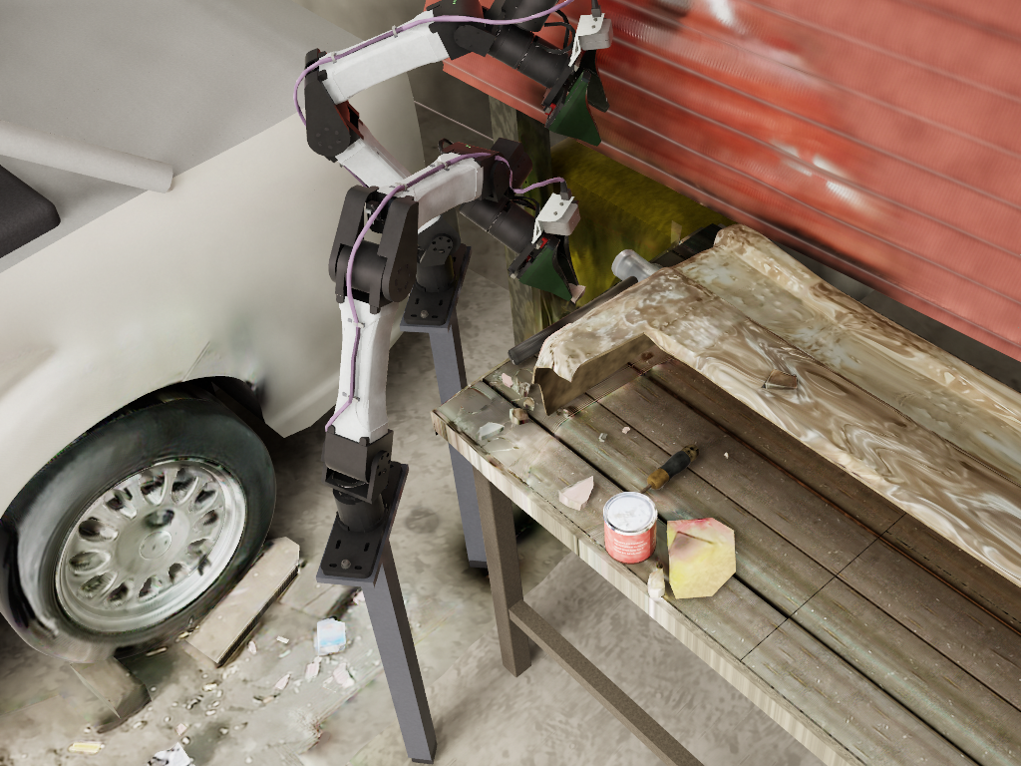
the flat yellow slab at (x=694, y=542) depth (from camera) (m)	1.6
